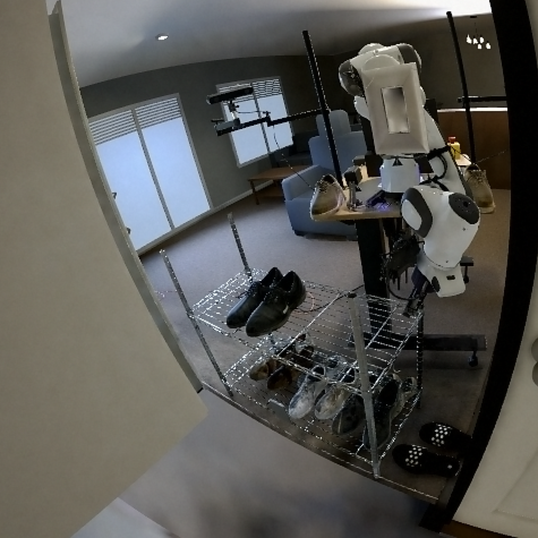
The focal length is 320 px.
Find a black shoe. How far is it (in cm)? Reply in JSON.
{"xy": [271, 306], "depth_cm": 113.1}
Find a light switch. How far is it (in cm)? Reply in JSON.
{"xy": [389, 128], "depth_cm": 41.8}
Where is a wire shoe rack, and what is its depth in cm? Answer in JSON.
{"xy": [360, 344], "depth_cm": 72.5}
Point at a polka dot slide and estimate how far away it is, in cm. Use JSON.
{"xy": [449, 441], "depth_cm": 109.9}
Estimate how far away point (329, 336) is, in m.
1.90
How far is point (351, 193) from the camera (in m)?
1.30
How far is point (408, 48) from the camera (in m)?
0.64
